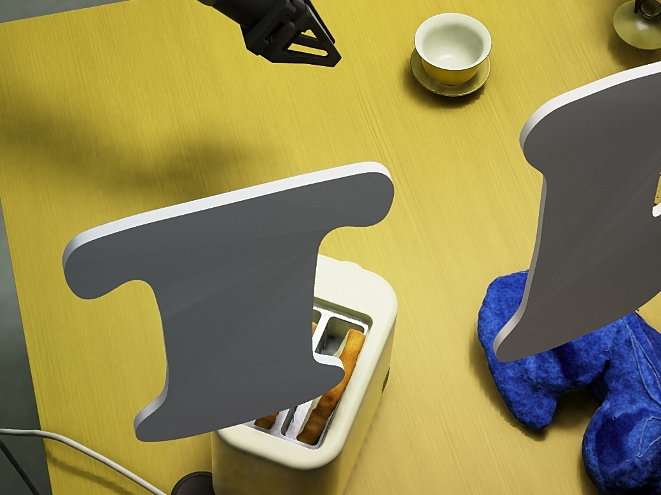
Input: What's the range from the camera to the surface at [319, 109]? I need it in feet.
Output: Approximately 5.7 feet.
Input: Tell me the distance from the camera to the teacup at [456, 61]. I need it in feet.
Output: That's 5.8 feet.
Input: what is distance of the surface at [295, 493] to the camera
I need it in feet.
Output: I'd say 4.5 feet.
